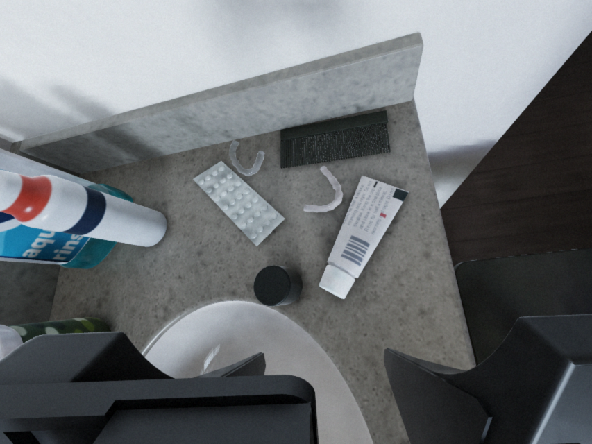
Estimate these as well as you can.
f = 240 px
Q1. Tell me the distance from the camera to the white tube seen at x=352, y=250. I need it in centimetres.
A1. 25 centimeters

Q2. What is the distance between the camera and the black comb seen at x=327, y=127? I need it in centimetres.
A2. 33 centimeters

Q3. Measure how far the surface at x=324, y=383 and the retainer seen at x=339, y=191 are from each other. I need it in centimetres.
A3. 28 centimeters

Q4. Hey, which is nearer the camera, the black cap seen at x=282, y=289 or the surface at x=324, y=383?
A4. the black cap seen at x=282, y=289

Q5. How far from the camera would you say the blister pack seen at x=210, y=181 is? I need it in centimetres.
A5. 37 centimeters

